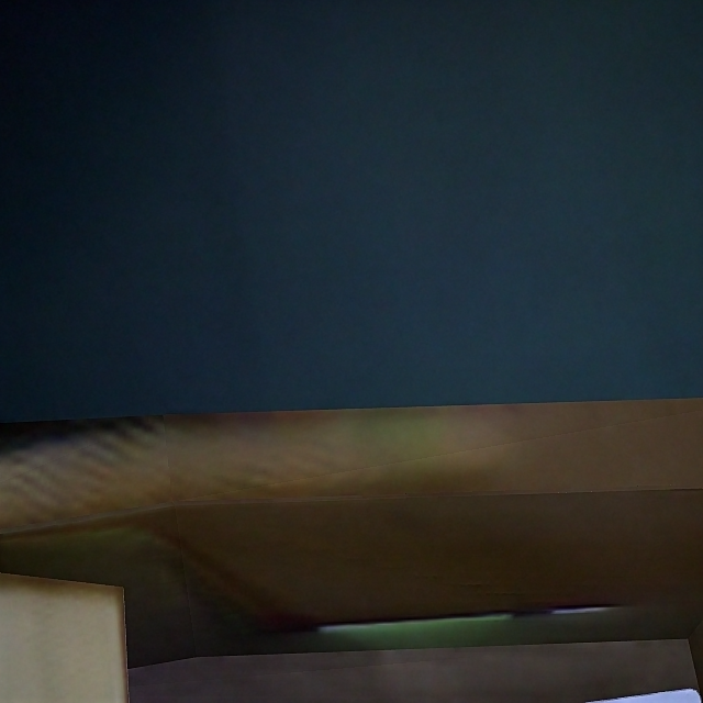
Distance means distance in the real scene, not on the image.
<question>What is the distance between pixel column 197, row 282 and pixel column 403, row 428, measured point to point?</question>
<answer>Roughly 0.78m.</answer>
<question>How far away does pixel column 286, row 266 sit from the point where this was shot?</question>
<answer>About 1.89m from the camera.</answer>
<question>Between pixel column 197, row 282 and pixel column 404, row 600, what's closest to the camera?</question>
<answer>That would be pixel column 404, row 600.</answer>
<question>Between pixel column 399, row 279 and pixel column 403, row 428, which is further from where the shot was taken?</question>
<answer>Pixel column 399, row 279 is the farther one.</answer>
<question>How much distance separates the camera from pixel column 259, row 286?</question>
<answer>Pixel column 259, row 286 sits about 1.88m away.</answer>
<question>So how far away from us is pixel column 632, row 147 in this picture?</question>
<answer>It's roughly 1.96m from the lens.</answer>
<question>What is the Euclidean distance between pixel column 286, row 266 and pixel column 404, row 600?</question>
<answer>It's about 0.65m.</answer>
<question>How much distance lies between pixel column 632, row 147 and pixel column 399, row 279, point to point?</question>
<answer>About 0.29m apart.</answer>
